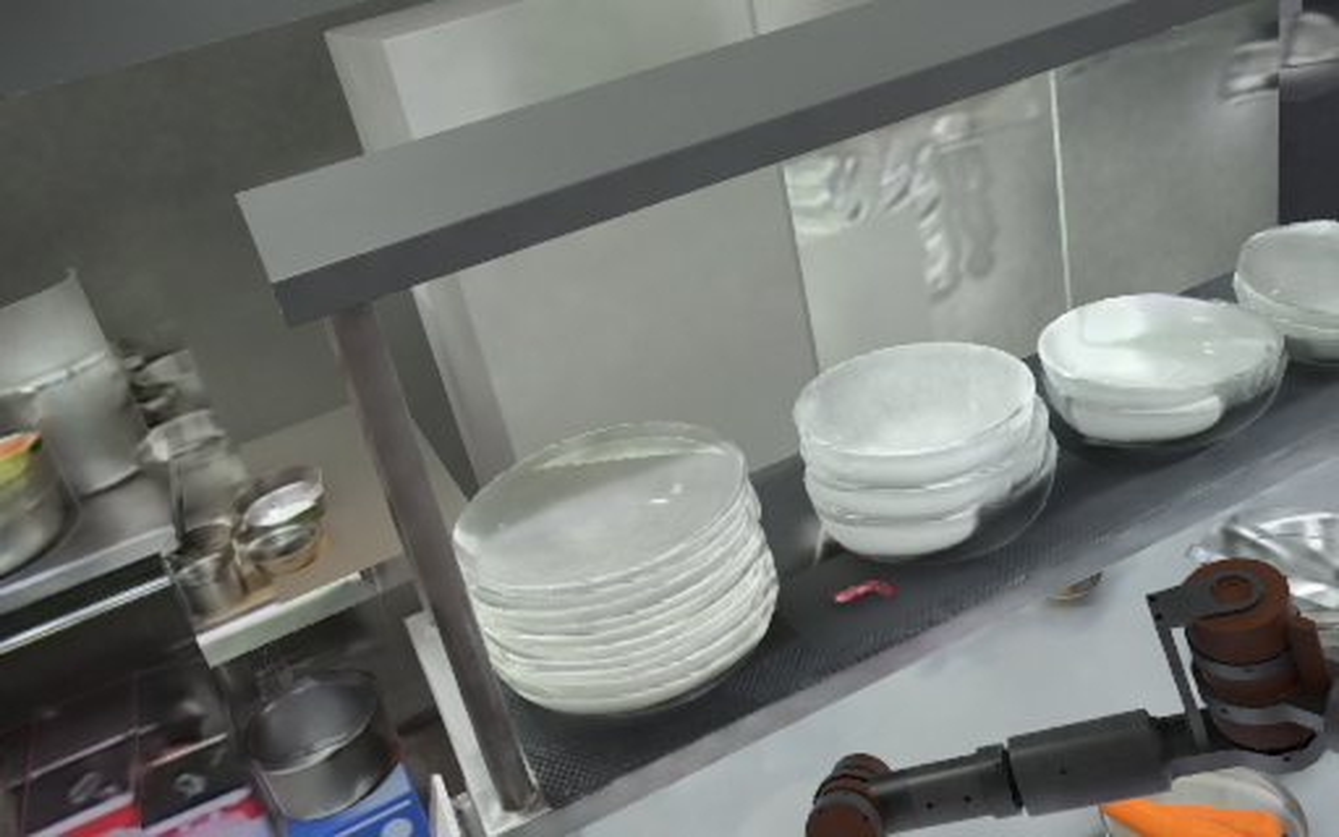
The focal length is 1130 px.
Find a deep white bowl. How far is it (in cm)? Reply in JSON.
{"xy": [948, 404], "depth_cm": 100.9}
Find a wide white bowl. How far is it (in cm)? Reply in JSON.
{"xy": [1172, 338], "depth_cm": 108.5}
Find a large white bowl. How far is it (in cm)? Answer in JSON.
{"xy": [696, 493], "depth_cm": 88.4}
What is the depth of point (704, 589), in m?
0.766
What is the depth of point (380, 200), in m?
0.716
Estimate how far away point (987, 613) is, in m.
0.877
